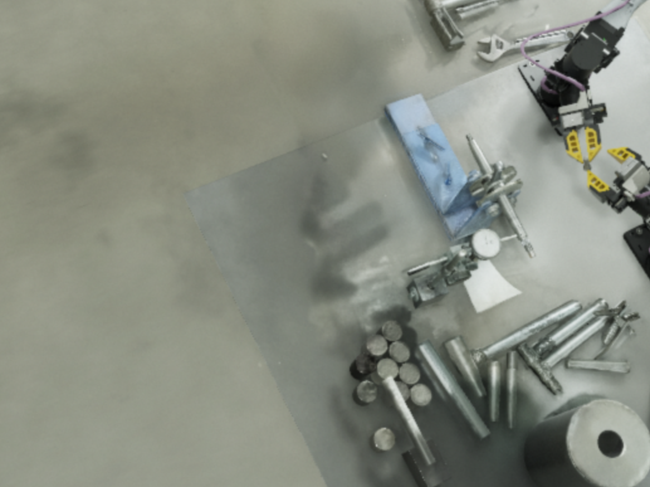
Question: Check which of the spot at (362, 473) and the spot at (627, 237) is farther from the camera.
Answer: The spot at (627, 237), by depth.

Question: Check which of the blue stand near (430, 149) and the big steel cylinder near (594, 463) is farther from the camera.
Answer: The blue stand, by depth.

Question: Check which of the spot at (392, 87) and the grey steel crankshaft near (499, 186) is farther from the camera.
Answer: The spot at (392, 87), by depth.

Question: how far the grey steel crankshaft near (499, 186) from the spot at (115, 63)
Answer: 0.86 metres

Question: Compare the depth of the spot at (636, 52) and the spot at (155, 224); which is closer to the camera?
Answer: It looks like the spot at (155, 224) is nearer.

